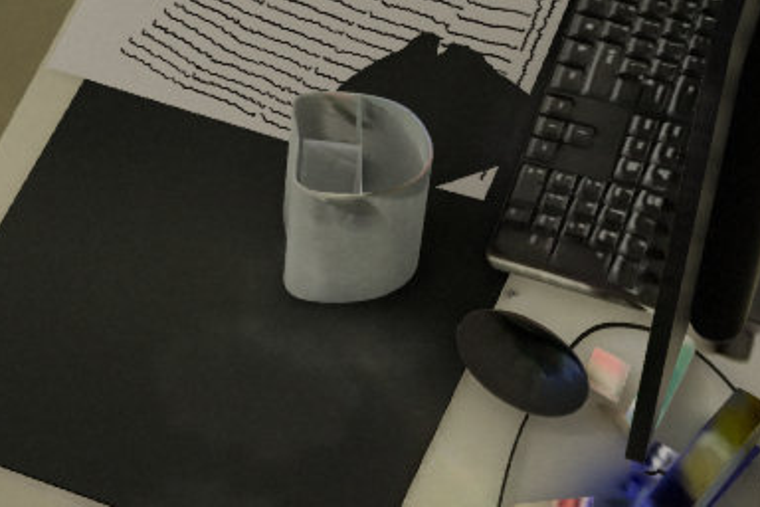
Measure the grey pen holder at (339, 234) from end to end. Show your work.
Physical size ≈ 12.9 cm
Edges: (347, 302), (365, 95)
Apparent size = √((365 - 347)² + (302 - 95)²) = 208 px
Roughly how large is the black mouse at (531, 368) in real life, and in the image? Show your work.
Physical size ≈ 9.2 cm
Edges: (458, 324), (585, 401)
Apparent size = √((585 - 458)² + (401 - 324)²) = 149 px
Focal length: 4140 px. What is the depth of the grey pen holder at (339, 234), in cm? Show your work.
Distance from the camera = focal length × physical size / apparent size = 4140 × 12.9 / 208 = 256.8 cm
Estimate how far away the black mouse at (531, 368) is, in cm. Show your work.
Distance from the camera = focal length × physical size / apparent size = 4140 × 9.2 / 149 = 255.6 cm
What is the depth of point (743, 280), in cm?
236.6
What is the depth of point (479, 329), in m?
2.51
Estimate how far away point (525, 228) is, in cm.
258.1
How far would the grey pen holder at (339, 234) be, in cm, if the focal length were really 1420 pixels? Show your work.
Distance from the camera = focal length × physical size / apparent size = 1420 × 12.9 / 208 = 88.1 cm
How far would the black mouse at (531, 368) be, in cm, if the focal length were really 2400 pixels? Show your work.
Distance from the camera = focal length × physical size / apparent size = 2400 × 9.2 / 149 = 148.2 cm
